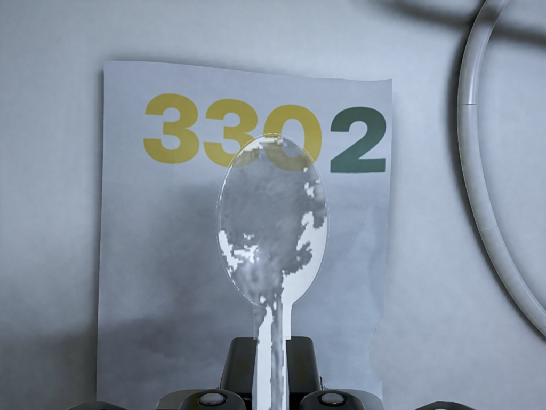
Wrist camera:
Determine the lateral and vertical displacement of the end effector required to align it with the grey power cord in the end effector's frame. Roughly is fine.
right by 0.09 m, up by 0.12 m
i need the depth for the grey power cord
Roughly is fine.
0.22 m
